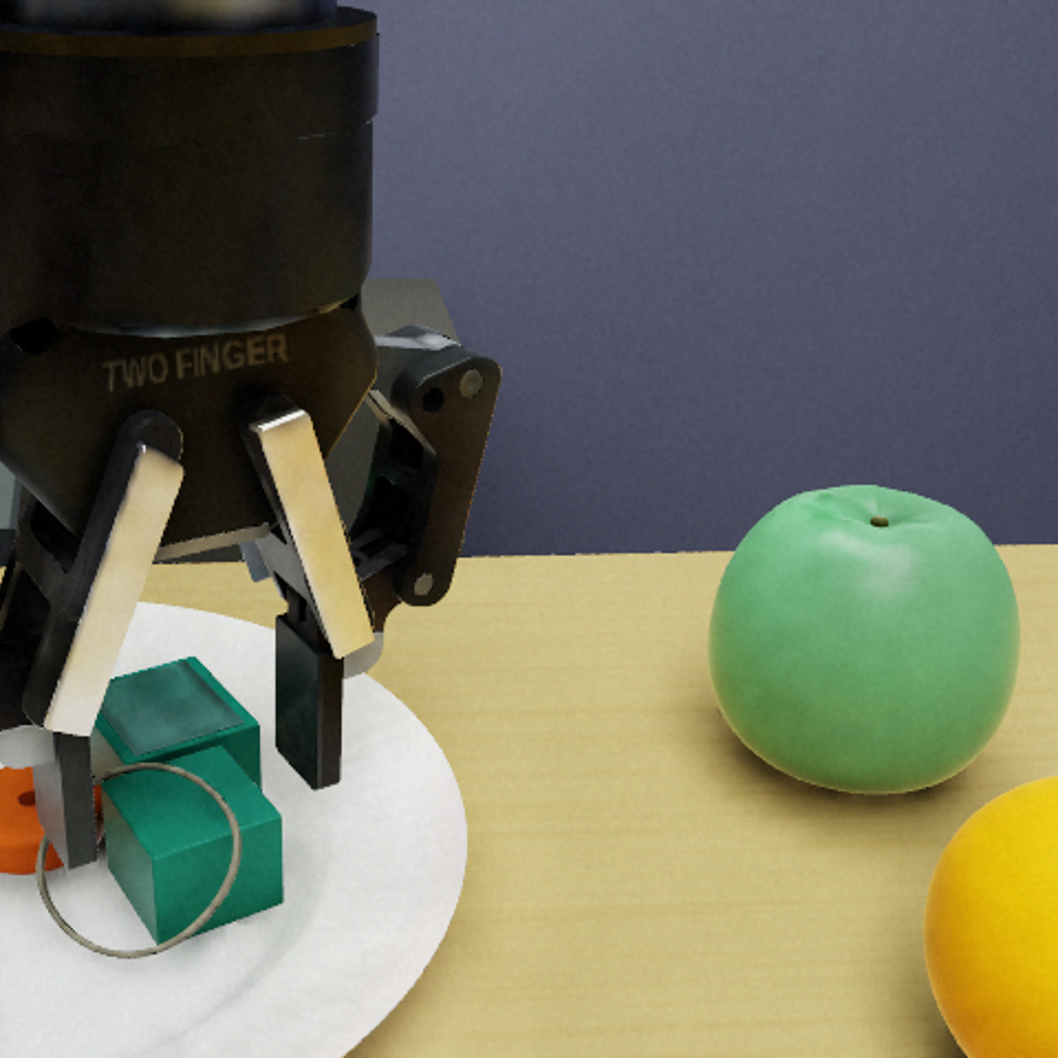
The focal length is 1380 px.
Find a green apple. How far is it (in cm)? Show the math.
Position in the image: (887, 668)
Edges: (864, 484), (864, 792)
Size in the image = 792 − 484 = 308 px
True size ≈ 8.1 cm
Distance = focal length × true size / size in the image = 1380 × 8.1 / 308 = 36.3 cm
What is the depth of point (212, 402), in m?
0.27
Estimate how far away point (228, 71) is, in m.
0.22
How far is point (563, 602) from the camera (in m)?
0.47
